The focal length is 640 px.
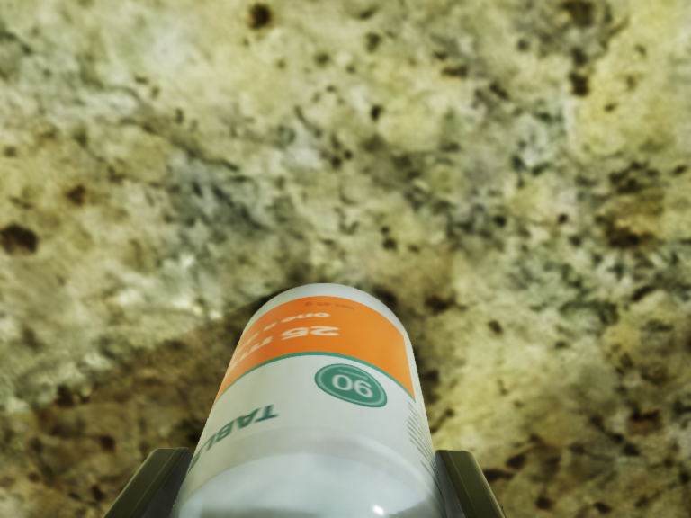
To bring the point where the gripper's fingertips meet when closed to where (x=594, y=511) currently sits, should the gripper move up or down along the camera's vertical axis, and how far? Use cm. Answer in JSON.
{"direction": "down", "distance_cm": 3.1}

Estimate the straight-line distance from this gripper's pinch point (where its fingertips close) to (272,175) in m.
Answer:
0.079

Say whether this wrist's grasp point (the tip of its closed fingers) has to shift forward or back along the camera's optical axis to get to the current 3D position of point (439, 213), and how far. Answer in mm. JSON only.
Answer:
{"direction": "forward", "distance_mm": 39}

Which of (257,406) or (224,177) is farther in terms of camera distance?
(224,177)

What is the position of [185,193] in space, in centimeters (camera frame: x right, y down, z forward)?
(-4.2, -1.7, 16.9)

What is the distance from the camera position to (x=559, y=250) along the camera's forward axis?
174mm

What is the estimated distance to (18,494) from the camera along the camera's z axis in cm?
19.6

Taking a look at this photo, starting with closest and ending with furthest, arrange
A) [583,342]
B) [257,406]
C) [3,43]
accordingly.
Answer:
1. [257,406]
2. [3,43]
3. [583,342]

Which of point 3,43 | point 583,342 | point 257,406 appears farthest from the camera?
point 583,342

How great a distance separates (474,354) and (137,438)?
4.04 inches

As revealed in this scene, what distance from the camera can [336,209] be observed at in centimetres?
17.0

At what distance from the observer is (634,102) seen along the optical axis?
0.533 feet

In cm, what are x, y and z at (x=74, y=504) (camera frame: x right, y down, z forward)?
(-8.4, 7.6, 19.8)

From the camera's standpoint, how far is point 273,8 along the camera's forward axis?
0.155 meters

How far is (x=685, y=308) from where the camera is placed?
0.179 meters

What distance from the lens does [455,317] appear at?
0.180 metres

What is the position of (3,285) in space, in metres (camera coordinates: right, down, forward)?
(-0.094, 0.007, 0.176)

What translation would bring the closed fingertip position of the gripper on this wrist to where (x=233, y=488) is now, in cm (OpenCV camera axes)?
(-1.1, -1.3, -3.5)

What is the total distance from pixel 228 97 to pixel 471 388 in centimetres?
10.6

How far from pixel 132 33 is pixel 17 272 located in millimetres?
72

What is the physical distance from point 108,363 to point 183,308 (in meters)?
0.028

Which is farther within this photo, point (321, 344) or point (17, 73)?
point (17, 73)

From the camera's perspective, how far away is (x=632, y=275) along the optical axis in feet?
0.578

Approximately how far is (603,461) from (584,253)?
6.7 centimetres

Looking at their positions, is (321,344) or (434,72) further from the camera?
(434,72)

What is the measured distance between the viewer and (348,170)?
0.167 meters

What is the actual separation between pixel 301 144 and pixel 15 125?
7.3 centimetres
